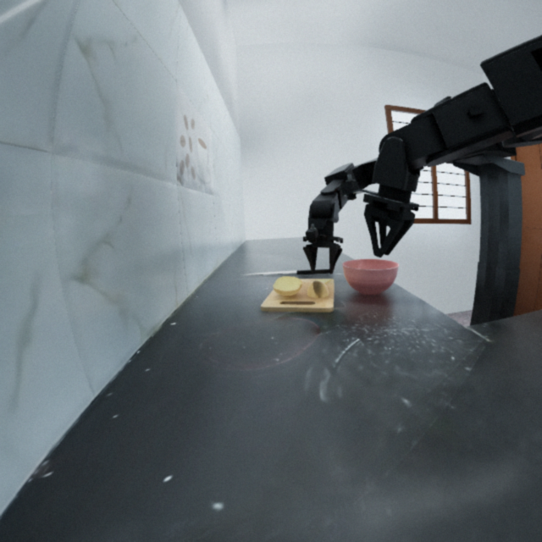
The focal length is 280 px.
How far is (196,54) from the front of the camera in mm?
767

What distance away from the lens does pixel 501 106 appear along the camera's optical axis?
21.1 centimetres

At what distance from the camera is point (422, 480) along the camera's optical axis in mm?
155

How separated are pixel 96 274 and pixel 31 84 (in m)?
0.256

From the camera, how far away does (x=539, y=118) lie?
0.590 ft

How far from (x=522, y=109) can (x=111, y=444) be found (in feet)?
1.955

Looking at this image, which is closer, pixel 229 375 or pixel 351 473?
pixel 351 473

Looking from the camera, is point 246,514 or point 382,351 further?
point 382,351

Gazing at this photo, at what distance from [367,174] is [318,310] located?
0.642 metres

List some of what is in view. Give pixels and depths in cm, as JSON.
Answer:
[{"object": "pink bowl", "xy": [361, 271], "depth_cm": 62.1}]

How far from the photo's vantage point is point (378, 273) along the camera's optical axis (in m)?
0.608

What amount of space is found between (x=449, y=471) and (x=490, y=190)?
84.5 cm

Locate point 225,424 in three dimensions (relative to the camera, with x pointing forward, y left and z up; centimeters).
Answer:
(25.5, 4.7, -16.1)

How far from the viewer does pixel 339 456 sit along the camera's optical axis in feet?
0.661

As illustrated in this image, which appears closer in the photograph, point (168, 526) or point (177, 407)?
point (168, 526)

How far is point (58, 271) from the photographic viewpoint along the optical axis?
0.243 metres

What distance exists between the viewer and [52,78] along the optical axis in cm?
18.6

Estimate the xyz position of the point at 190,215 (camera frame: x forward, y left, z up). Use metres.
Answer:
(0.783, 0.238, 0.165)
